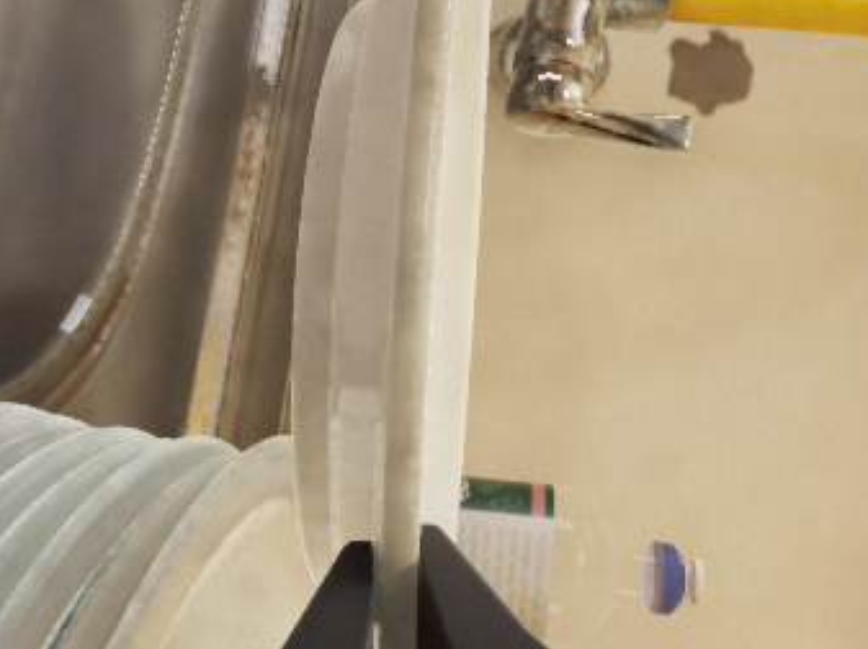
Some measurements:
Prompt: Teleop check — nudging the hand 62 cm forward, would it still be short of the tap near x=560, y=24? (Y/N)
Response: N

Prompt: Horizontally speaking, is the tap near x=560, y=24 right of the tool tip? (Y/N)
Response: Y

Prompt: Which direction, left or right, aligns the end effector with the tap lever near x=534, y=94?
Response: Right

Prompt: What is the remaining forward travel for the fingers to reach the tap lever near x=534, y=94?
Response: 30.3 cm

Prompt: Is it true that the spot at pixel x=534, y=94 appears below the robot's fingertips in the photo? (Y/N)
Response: N

